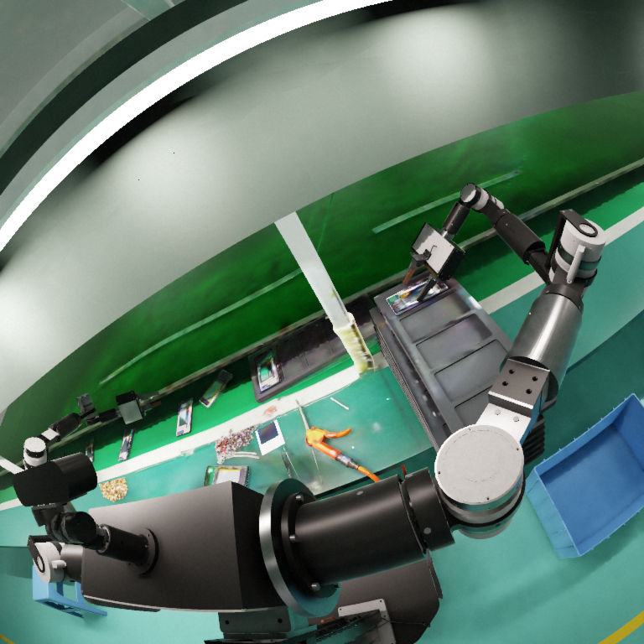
The camera sees the phone at x=219, y=386 at a depth of 1.237 meters.
The camera's distance to the dark grey tray at x=328, y=348 comes out to 1.118 meters.
The camera is separated from the air blow gun at x=313, y=436 by 0.887 meters.
Comparing the white post at x=331, y=303 and the blue crate at x=566, y=501, the smaller distance from the camera belongs to the white post.
Measured from the camera, the farther of the spot at x=488, y=334 and the spot at x=300, y=136 is the spot at x=488, y=334.
